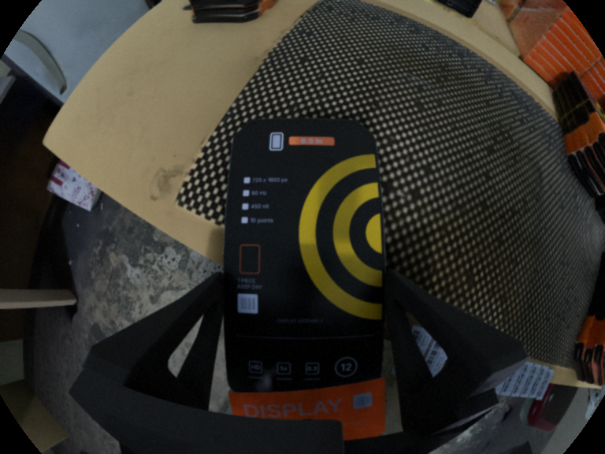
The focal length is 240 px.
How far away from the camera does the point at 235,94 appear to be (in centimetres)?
15.5

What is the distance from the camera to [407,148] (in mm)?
146

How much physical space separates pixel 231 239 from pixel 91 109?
0.23 m

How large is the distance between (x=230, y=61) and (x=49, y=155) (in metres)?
1.61

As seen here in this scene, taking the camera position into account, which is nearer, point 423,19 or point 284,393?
point 284,393

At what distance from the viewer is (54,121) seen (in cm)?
15.8

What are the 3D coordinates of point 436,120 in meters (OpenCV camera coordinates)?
(0.104, -0.082, 0.151)

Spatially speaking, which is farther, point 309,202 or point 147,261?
point 147,261

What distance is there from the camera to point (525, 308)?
4.91 inches

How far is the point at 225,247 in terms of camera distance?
0.12m

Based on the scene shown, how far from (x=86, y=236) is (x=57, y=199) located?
473 mm

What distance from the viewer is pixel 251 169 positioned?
12.7 centimetres

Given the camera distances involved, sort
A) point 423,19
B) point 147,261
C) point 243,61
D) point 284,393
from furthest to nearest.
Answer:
point 147,261
point 423,19
point 243,61
point 284,393

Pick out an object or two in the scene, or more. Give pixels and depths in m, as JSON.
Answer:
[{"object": "beige board", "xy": [524, 76], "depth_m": 0.177}]

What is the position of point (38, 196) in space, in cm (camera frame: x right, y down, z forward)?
(-162.1, -18.7, 80.3)

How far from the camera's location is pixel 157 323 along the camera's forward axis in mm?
62

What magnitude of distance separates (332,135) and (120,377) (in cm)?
14.4

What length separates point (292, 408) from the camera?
0.10 m
